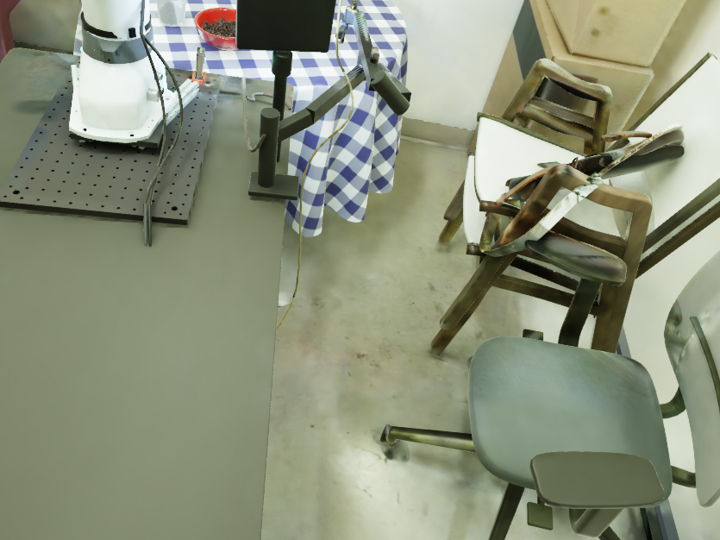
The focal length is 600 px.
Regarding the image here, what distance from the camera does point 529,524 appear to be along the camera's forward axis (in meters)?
1.28

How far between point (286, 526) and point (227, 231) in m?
0.85

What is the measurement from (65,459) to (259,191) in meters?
0.54

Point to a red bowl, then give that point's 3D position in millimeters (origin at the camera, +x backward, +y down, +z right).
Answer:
(215, 12), at (-1583, -678, -382)

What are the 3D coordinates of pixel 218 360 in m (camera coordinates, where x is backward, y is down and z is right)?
(-0.860, 0.128, -0.202)

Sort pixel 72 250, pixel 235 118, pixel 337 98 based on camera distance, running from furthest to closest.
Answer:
pixel 235 118, pixel 337 98, pixel 72 250

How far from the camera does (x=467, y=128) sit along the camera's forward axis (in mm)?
2664

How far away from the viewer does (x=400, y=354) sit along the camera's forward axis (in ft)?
6.28

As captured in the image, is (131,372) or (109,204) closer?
(131,372)

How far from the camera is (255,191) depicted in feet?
3.55

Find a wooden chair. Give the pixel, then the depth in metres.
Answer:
[538, 291], 1.669 metres

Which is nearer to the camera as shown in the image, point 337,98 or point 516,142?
point 337,98

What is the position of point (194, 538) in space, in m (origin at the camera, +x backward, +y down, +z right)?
(-0.698, 0.310, -0.191)

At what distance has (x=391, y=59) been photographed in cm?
166.5

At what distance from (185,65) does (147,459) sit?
41.31 inches

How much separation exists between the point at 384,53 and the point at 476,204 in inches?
20.27

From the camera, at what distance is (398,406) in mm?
1787

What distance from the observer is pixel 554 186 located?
1391mm

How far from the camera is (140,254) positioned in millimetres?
966
